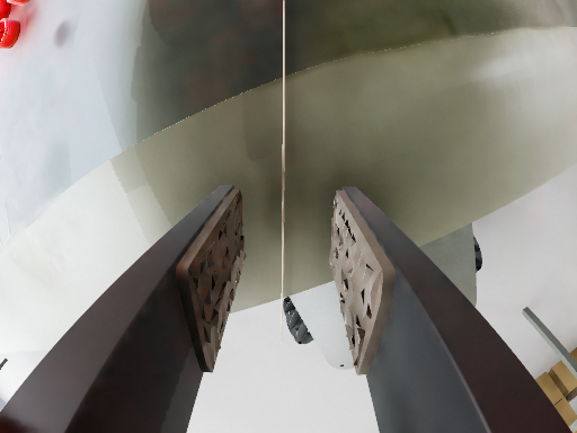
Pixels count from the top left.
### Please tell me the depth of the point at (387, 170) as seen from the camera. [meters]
0.084 m

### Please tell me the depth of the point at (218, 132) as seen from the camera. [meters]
0.080 m

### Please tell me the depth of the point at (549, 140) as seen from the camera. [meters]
0.076 m

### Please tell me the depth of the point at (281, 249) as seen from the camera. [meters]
0.094 m

